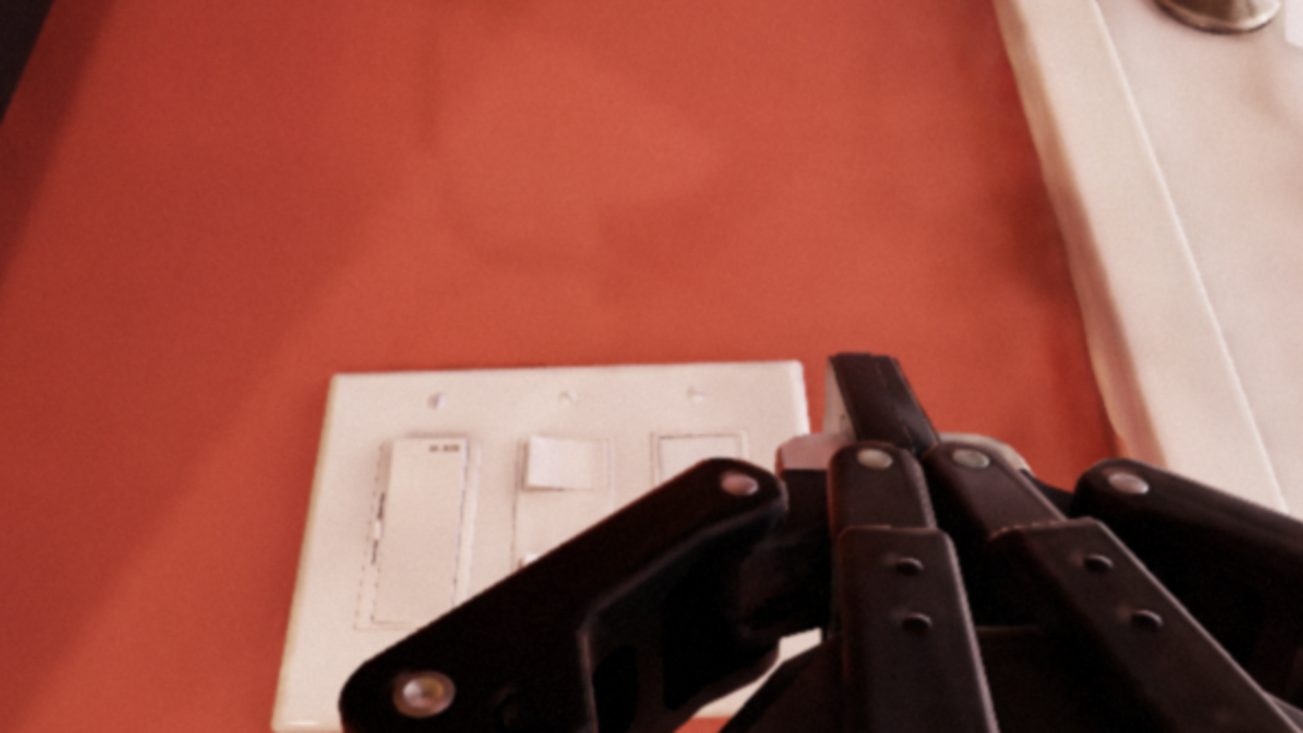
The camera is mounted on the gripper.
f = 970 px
width across the light switch @ (424, 535):
0.025 metres
the light switch @ (424, 535) end-to-end length:
0.061 metres
the light switch @ (424, 535) distance to camera:
0.313 metres
